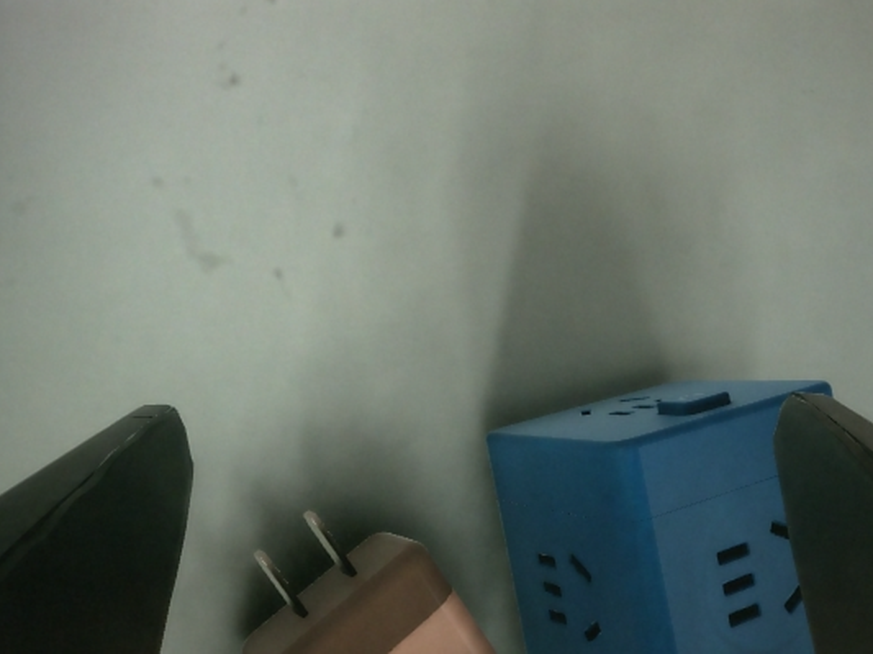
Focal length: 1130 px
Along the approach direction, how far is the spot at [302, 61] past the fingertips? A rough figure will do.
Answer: Approx. 12 cm.
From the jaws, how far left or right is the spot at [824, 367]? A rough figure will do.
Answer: Right: 9 cm.
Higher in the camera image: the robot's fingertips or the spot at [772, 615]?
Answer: The robot's fingertips.
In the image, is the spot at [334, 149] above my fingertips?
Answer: Yes.
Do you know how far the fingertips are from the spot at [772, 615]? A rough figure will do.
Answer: Approx. 12 cm.
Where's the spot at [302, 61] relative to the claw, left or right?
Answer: Left.
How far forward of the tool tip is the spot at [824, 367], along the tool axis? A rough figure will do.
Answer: Approx. 10 cm.
